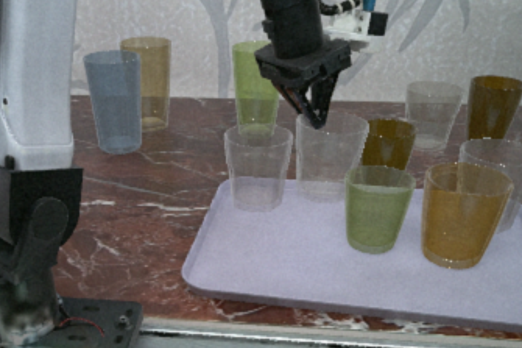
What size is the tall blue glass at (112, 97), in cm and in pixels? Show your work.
True size: about 15.8 cm
Endpoints: (111, 50), (114, 154)
Size in pixels = sqrt((114 - 111)^2 + (154 - 50)^2) = 104 px
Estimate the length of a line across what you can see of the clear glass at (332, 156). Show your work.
True size: about 11.4 cm
Endpoints: (332, 110), (332, 202)
Size in pixels = 202 - 110 = 92 px
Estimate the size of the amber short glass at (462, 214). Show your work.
True size: about 11.4 cm
Endpoints: (452, 268), (473, 163)
Size in pixels = sqrt((473 - 452)^2 + (268 - 163)^2) = 107 px
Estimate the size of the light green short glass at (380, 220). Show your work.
True size: about 10.0 cm
Endpoints: (380, 165), (380, 253)
Size in pixels = 253 - 165 = 88 px
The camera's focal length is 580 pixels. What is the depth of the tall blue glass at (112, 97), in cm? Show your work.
Distance = focal length * true size / size in pixels = 580 * 15.8 / 104 = 88.1 cm
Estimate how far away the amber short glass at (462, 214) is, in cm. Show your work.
Distance = focal length * true size / size in pixels = 580 * 11.4 / 107 = 61.8 cm
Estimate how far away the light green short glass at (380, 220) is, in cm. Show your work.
Distance = focal length * true size / size in pixels = 580 * 10.0 / 88 = 65.9 cm
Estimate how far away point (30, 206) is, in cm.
42.7
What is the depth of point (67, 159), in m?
0.440
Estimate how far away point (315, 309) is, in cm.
55.6
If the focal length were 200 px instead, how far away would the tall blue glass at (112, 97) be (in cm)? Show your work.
Distance = focal length * true size / size in pixels = 200 * 15.8 / 104 = 30.4 cm
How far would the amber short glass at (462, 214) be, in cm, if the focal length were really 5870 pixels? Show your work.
Distance = focal length * true size / size in pixels = 5870 * 11.4 / 107 = 625.4 cm
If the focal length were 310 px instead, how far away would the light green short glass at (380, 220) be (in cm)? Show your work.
Distance = focal length * true size / size in pixels = 310 * 10.0 / 88 = 35.2 cm
